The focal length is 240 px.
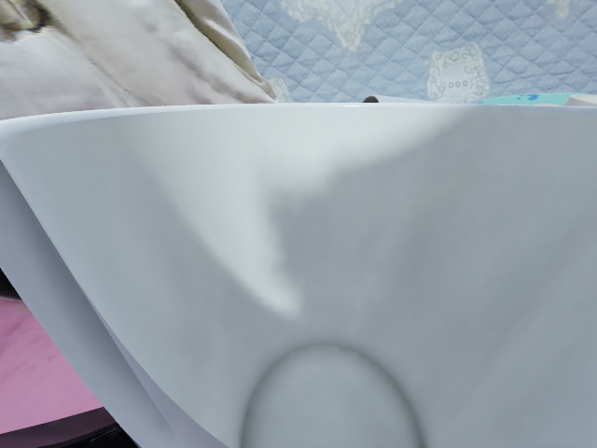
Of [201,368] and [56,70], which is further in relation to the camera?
[56,70]

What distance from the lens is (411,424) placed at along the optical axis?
3.38 inches

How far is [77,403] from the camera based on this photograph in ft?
0.36

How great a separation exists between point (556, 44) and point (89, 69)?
568 millimetres

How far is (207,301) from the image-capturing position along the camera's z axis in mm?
66

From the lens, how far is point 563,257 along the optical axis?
43 millimetres

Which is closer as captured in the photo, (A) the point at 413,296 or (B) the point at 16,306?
(A) the point at 413,296

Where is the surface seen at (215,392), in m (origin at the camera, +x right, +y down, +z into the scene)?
(-0.024, 0.048, 0.068)

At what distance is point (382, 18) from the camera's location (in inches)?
13.57

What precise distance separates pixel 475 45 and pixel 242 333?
489 mm

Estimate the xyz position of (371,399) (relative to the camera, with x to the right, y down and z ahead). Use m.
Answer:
(0.029, 0.068, 0.093)

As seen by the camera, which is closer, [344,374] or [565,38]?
[344,374]

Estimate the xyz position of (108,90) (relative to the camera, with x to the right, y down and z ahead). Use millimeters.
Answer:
(-124, -87, 155)

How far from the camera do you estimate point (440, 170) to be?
6.6cm

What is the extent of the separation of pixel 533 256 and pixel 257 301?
7.8 cm

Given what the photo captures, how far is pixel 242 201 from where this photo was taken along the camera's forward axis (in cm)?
7.2

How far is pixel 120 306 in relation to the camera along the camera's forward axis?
0.03 m

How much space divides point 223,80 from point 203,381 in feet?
0.71

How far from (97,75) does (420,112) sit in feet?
0.64

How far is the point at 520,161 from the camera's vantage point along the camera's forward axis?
51mm

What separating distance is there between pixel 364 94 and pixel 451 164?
361 mm

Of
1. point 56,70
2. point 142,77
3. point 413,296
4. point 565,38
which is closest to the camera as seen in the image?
point 413,296

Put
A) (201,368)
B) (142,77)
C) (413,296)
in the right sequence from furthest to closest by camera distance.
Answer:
(142,77) → (413,296) → (201,368)
